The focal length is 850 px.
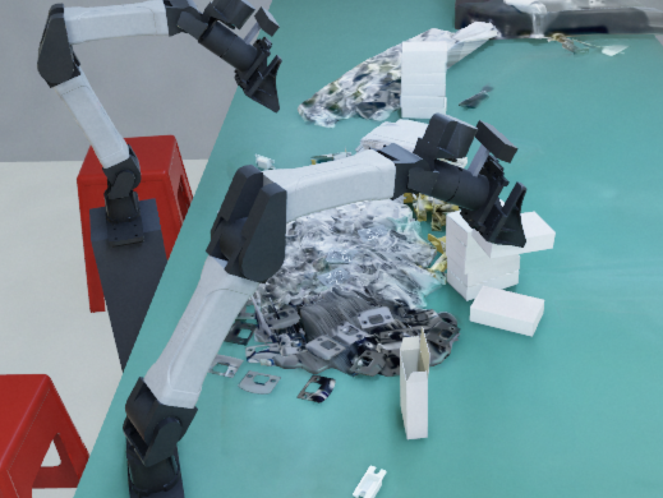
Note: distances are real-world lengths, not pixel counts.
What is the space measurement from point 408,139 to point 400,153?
2.146 feet

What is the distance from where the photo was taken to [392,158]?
1.187 m

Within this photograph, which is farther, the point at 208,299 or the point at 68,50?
the point at 68,50

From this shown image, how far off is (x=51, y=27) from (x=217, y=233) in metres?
0.675

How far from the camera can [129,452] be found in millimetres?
1174

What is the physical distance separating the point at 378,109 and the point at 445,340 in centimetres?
97.4

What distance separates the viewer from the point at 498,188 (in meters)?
1.257

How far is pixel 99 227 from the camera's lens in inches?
71.58

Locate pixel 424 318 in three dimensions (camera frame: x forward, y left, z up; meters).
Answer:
(1.480, -0.163, -0.121)

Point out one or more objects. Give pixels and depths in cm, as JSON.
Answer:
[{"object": "open cardboard box", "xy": [415, 410], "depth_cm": 122.2}]

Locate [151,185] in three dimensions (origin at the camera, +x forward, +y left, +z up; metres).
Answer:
(2.619, 0.543, 0.192)

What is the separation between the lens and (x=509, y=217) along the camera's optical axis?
4.211 ft

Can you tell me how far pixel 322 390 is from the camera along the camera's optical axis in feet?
4.424

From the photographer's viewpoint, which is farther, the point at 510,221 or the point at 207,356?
the point at 510,221

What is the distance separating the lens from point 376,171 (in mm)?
1153

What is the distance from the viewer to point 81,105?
1.667 m

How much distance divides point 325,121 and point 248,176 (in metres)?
1.115

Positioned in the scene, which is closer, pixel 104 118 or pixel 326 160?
pixel 104 118
